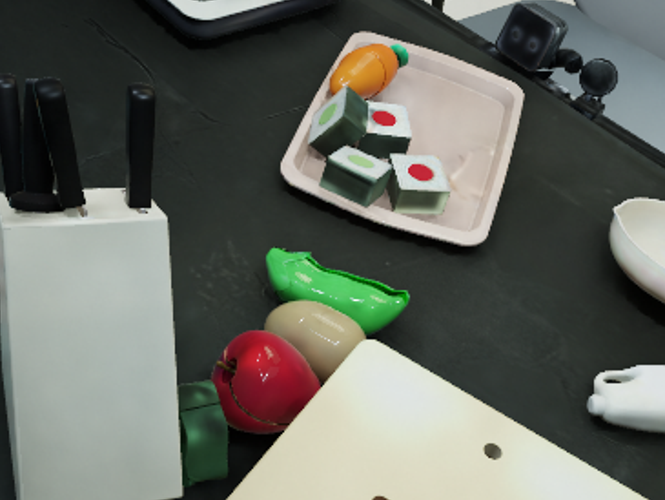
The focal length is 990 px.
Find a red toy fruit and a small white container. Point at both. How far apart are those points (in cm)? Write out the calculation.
Red toy fruit: pixel (265, 367), depth ≈ 49.7 cm
Small white container: pixel (645, 404), depth ≈ 58.0 cm
Offset in the image plane ≈ 21.6 cm
Depth offset = 58.0 - 49.7 = 8.3 cm
Total distance = √(offset in the image plane² + depth offset²) = √(21.6² + 8.3²) = 23.1 cm
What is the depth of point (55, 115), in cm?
40.1
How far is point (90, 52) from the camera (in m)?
0.728
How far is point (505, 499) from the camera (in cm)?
40.5
